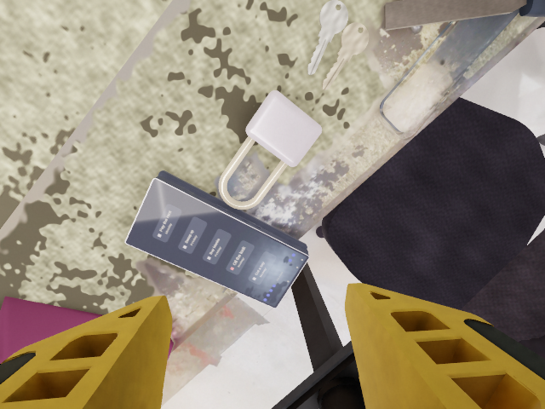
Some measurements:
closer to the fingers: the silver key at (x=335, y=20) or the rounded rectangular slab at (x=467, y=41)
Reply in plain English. Nearer: the silver key
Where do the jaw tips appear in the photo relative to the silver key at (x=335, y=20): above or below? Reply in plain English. In the photo, the jaw tips are below the silver key at (x=335, y=20).
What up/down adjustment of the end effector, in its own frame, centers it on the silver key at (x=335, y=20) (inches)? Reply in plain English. The TCP, moving up or down in the end effector's frame to center on the silver key at (x=335, y=20), needs to go 3.9 in up.
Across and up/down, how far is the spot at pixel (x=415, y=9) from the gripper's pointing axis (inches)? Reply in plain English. The in-plane displacement from the gripper axis to the spot at pixel (x=415, y=9) amounts to 5.5 in right and 4.2 in up.
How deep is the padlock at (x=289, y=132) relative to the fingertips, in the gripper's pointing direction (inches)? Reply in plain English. About 6.8 in along the axis.
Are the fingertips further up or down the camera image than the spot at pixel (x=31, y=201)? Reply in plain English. In the camera image, the fingertips appear further down.
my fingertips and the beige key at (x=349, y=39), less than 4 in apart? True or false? false
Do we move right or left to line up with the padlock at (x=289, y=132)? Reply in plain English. Should be right.
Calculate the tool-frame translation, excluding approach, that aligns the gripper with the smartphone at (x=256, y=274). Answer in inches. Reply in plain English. The gripper should go 0.1 in left and 5.0 in down.
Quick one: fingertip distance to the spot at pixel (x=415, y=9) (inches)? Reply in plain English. I'd put it at 10.8 in.
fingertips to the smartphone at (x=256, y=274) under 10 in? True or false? true
